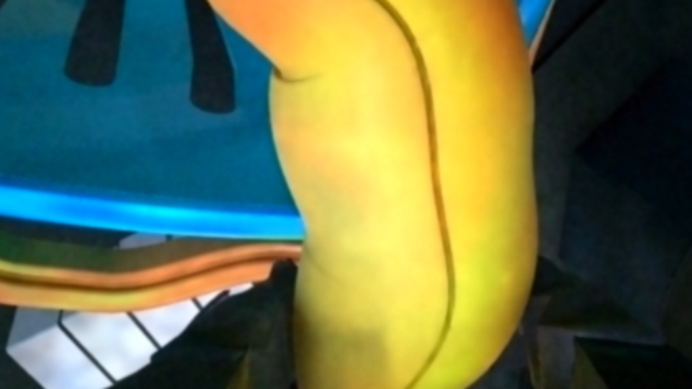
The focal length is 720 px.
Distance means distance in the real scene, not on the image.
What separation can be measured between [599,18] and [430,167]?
19.7cm

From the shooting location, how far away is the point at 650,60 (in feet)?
0.875

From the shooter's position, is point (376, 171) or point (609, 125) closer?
point (376, 171)

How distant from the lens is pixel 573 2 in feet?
0.833

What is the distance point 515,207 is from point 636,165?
17.8 cm

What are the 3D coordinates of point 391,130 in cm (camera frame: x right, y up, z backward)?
(0.5, 0.7, -8.3)

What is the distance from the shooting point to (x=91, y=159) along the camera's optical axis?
16.9cm

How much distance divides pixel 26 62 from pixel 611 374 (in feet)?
0.539

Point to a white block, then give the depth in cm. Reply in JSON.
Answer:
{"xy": [36, 330], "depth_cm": 28.7}

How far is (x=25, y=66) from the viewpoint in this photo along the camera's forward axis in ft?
0.618

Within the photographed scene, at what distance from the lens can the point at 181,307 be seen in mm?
291

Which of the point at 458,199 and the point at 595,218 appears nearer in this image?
the point at 458,199

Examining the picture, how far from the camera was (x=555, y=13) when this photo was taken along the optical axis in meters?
0.255

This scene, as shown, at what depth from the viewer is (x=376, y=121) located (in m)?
0.083

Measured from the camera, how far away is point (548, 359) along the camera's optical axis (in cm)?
9.8

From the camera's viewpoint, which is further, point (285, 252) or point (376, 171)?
point (285, 252)

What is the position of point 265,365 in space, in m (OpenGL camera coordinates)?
(-0.011, -0.023, -0.100)

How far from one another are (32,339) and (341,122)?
0.241 metres
